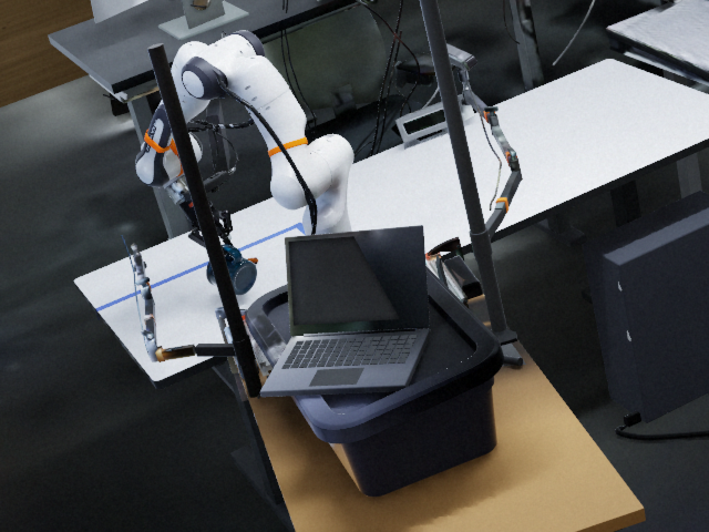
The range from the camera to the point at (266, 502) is 4.5 m.
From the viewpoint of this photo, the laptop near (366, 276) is 3.1 m away.
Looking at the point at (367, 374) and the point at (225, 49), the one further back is the point at (225, 49).
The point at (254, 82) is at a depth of 3.5 m.
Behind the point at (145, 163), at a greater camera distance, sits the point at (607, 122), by 0.7 m.
